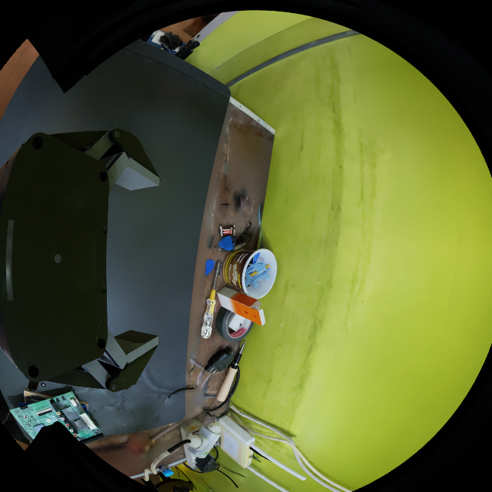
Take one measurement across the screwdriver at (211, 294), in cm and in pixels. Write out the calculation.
True size ≈ 16.7 cm
Opposite edges: (205, 338), (217, 262)
Size in pixels = √((217 − 205)² + (338 − 262)²) = 77 px
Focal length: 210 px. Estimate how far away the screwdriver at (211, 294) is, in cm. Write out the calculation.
Distance = focal length × true size ÷ size in pixels = 210 × 16.7 ÷ 77 = 45.5 cm
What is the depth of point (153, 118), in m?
0.29
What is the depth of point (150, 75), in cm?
26.2
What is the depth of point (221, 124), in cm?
39.8
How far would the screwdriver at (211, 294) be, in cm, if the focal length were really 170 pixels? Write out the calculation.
Distance = focal length × true size ÷ size in pixels = 170 × 16.7 ÷ 77 = 36.9 cm
